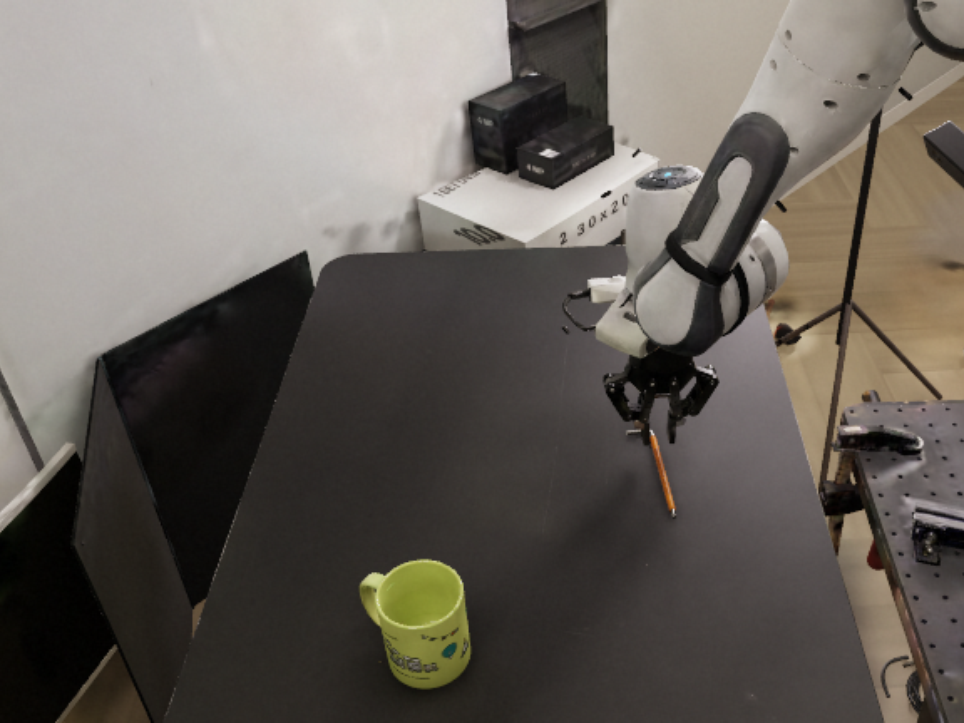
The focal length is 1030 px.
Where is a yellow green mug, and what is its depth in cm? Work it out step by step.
Location: (439, 635)
Opposite edges: (402, 564), (443, 686)
Apparent size = √((443 − 402)² + (686 − 564)²) = 129 px
Real size ≈ 12.6 cm
Distance from the camera = focal length × real size ÷ apparent size = 1030 × 12.6 ÷ 129 = 100.6 cm
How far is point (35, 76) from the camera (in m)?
1.492
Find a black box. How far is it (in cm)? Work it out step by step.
Location: (564, 156)
Opposite edges: (519, 177), (614, 127)
Apparent size = √((614 − 519)² + (177 − 127)²) = 107 px
Real size ≈ 23.3 cm
Distance from the camera = focal length × real size ÷ apparent size = 1030 × 23.3 ÷ 107 = 224.3 cm
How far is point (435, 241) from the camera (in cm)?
214.4
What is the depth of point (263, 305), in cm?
193.4
